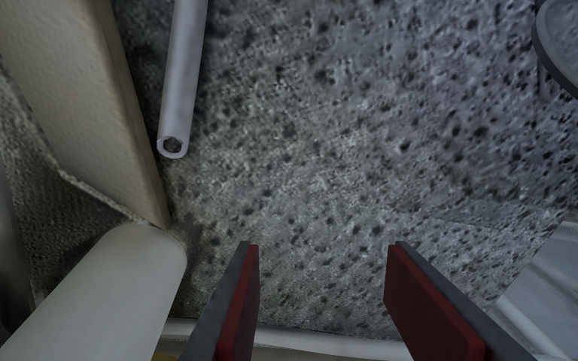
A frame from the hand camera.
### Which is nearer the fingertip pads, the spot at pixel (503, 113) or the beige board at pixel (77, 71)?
beige board

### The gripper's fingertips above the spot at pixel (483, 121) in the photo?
no

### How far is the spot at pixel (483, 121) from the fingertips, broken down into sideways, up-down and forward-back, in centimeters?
right by 14, up by 5, forward by 12

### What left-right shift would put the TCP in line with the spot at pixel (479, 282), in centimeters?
right by 19

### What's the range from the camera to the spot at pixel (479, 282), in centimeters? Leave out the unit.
27

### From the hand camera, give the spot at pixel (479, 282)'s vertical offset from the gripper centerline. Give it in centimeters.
down by 12

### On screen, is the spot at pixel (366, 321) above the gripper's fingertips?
no

